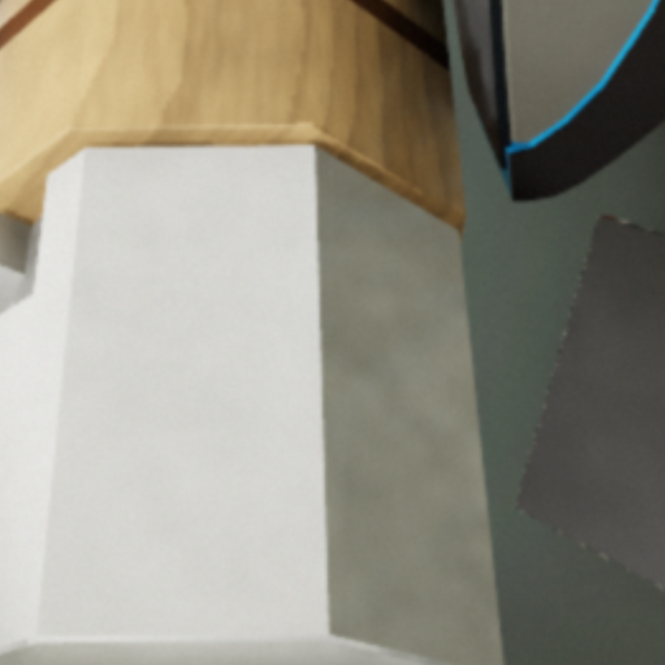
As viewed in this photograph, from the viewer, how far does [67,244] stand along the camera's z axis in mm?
83

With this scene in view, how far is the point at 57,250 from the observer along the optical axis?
83 mm

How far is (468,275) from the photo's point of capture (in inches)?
12.08

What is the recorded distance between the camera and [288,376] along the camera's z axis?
7.8cm

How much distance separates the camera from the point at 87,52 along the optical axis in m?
0.088

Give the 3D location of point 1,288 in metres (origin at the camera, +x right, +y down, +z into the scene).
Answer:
(-0.027, -0.004, 0.095)

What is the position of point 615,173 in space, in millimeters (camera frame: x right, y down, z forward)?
(66, -38, 277)

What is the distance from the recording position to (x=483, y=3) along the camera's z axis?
99mm

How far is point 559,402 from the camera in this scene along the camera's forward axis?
0.723ft

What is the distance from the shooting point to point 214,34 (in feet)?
0.293

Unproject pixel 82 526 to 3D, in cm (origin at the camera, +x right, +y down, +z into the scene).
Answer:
(-1.5, 1.2, 7.3)

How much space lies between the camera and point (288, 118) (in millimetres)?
86
